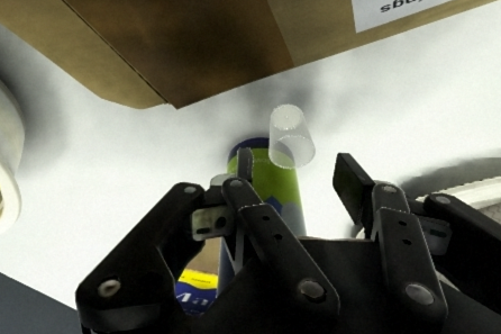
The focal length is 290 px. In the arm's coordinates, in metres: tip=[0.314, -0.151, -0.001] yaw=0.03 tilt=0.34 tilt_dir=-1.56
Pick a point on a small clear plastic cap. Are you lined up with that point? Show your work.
Small clear plastic cap: at (287, 141)
Where the gripper would land: (285, 120)
Offset right in the picture ≈ 0.002 m
Offset up in the picture ≈ -0.009 m
Picture right, in the arm's axes = (cos(yaw), sin(yaw)) = (cos(0.03), sin(0.03)) = (1.000, 0.030)
Picture up, in the arm's axes = (-sin(yaw), cos(yaw)) = (-0.030, 1.000)
Move = offset right × picture right + offset up × picture up = 0.002 × (1.000, 0.030) + (-0.009) × (-0.030, 1.000) = (0.002, -0.009) m
Target = tip + move = (0.314, -0.151) + (0.002, -0.009) = (0.316, -0.160) m
Length of the move = √(0.002² + (-0.009)²) = 0.009 m
Lined up (within 0.02 m)? 0.009 < 0.02, so yes
